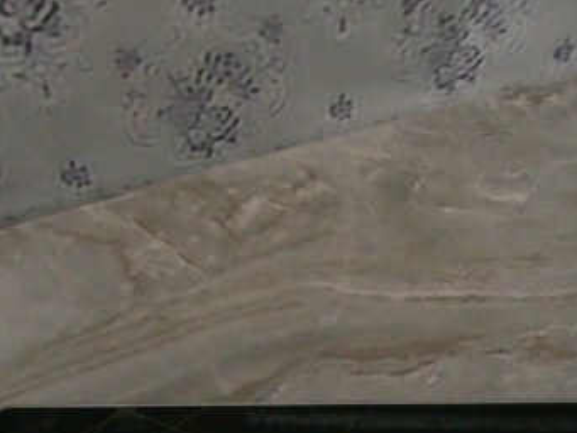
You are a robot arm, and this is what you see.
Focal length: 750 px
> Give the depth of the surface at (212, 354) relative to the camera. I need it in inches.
It's roughly 10.0 in from the lens.
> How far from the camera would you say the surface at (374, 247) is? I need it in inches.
Close to 11.3 in.
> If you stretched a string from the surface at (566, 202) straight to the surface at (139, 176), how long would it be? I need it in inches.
Approximately 6.9 in.
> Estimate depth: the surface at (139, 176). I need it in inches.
It's about 12.2 in away.
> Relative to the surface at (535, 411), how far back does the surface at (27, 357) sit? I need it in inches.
by 6.2 in
